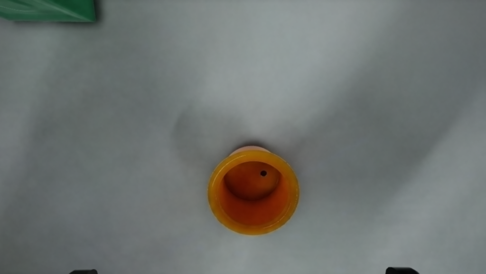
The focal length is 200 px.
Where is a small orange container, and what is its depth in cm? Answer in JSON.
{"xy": [248, 198], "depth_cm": 14.1}
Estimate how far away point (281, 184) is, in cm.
13.0
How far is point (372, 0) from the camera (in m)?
0.120
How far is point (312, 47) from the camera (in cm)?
12.5
